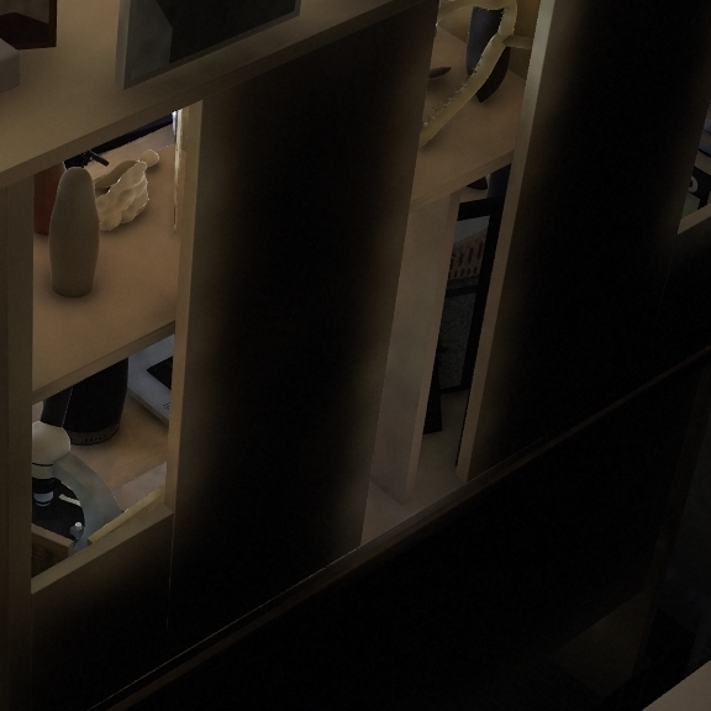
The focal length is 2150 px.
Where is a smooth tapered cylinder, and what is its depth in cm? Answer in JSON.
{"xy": [75, 209], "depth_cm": 198.9}
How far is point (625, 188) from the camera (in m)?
2.43
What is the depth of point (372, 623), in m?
2.62
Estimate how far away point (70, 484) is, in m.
2.25
